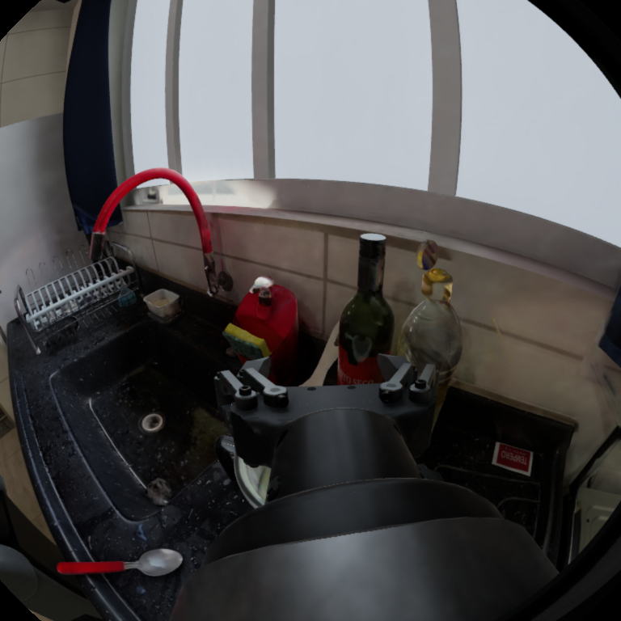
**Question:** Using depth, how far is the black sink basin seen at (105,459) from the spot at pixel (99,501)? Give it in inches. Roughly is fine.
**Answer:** Around 5 inches

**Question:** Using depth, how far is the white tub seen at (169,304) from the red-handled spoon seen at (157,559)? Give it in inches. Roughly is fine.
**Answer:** Around 24 inches

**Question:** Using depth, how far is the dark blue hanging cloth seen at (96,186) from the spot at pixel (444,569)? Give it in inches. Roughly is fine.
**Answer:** Around 44 inches

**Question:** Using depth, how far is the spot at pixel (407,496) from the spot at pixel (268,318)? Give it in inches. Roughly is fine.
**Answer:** Around 17 inches

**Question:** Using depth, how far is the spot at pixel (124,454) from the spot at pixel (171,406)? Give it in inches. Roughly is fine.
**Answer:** Around 7 inches

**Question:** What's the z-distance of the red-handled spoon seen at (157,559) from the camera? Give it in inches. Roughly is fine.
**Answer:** Around 9 inches

